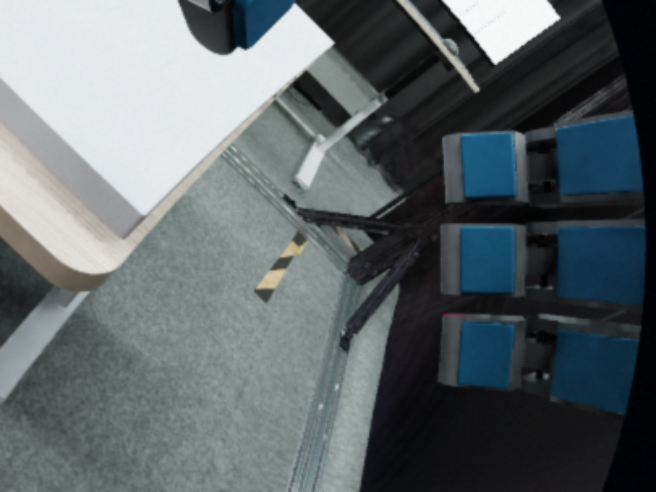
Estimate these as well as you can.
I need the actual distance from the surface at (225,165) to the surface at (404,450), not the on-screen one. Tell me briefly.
Estimated: 100.0 centimetres.

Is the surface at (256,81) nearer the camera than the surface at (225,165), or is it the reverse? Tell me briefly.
That's the surface at (256,81).

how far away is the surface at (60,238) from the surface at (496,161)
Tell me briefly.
I'd say 16.2 centimetres.

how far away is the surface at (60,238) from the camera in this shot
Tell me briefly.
It's roughly 16.0 centimetres from the lens.

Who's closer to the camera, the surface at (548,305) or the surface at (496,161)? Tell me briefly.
the surface at (496,161)

